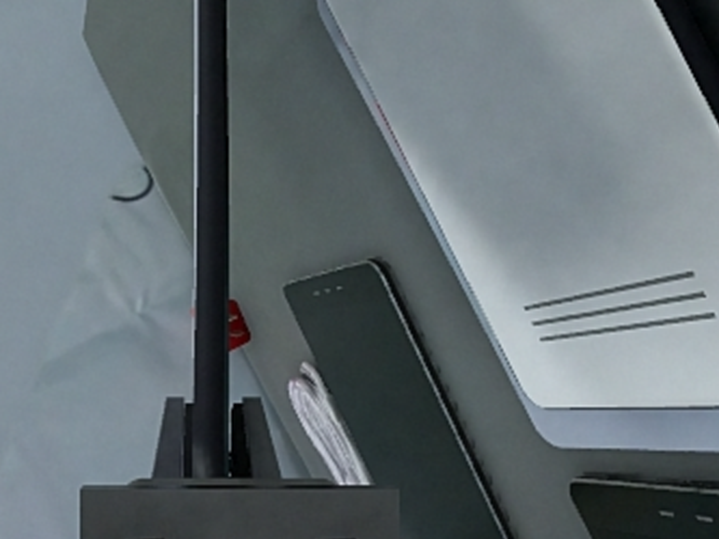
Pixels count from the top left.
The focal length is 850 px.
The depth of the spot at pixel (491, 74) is 27 centimetres.
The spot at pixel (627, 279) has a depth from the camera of 26 centimetres.
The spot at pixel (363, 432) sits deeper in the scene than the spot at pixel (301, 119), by 9 centimetres.
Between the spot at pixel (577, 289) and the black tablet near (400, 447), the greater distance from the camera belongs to the black tablet near (400, 447).
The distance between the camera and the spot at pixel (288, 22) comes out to 39 centimetres.
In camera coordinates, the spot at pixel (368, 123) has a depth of 37 centimetres.
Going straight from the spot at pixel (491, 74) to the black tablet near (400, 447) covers 26 centimetres.
